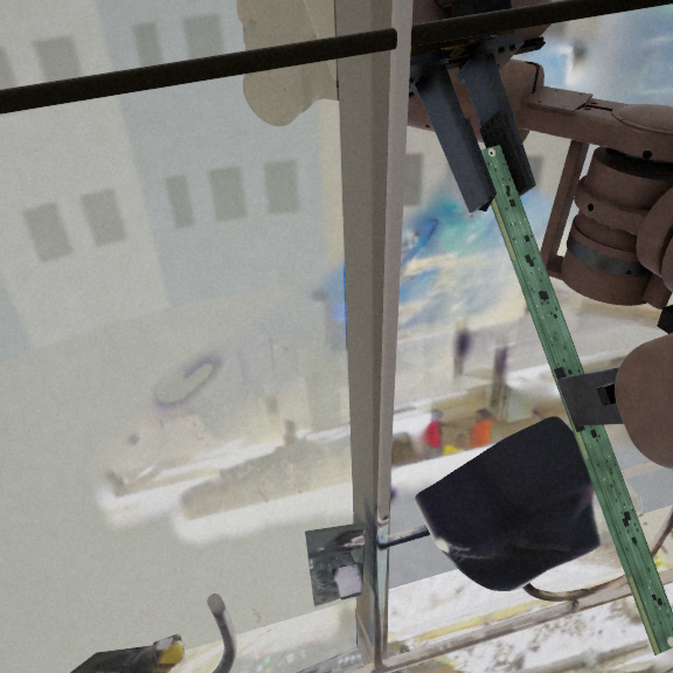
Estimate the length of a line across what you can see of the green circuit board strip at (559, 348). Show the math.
True span: about 30.5 cm
Edge pixels: (487, 148), (669, 649)
Apparent span = sqrt((669 - 487)^2 + (649 - 148)^2) = 533 px
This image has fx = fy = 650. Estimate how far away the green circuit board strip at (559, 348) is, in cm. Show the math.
Distance from the camera = focal length * true span / apparent span = 650 * 30.5 / 533 = 37.2 cm
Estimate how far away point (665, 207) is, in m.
0.491
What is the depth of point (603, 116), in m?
0.522
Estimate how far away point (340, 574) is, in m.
0.456
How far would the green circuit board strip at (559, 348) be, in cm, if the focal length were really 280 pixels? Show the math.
Distance from the camera = focal length * true span / apparent span = 280 * 30.5 / 533 = 16.0 cm
